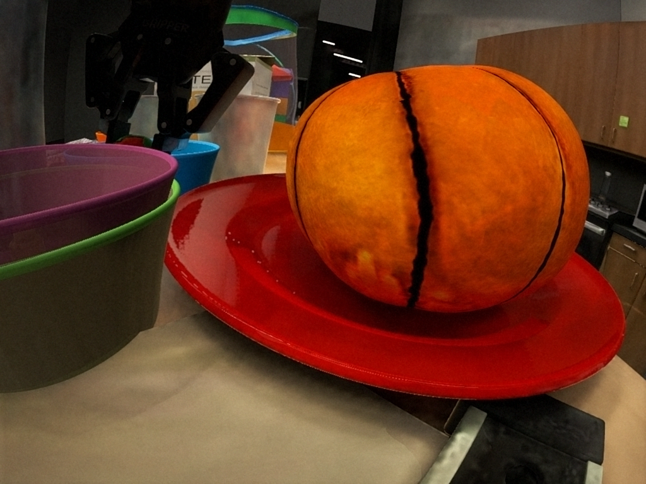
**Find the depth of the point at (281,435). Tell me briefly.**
Close to 6.3 cm.

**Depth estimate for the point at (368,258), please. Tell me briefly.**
9.1 cm or so.

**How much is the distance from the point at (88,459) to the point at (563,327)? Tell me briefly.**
Around 15.9 cm, point to point.

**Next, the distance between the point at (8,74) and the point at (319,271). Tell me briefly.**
It's about 19.8 cm.

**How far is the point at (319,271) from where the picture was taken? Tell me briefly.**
The camera is 15.3 cm from the point at (319,271).

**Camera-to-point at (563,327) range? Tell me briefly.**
Looks like 10.5 cm.

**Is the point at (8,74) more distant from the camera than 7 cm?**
Yep

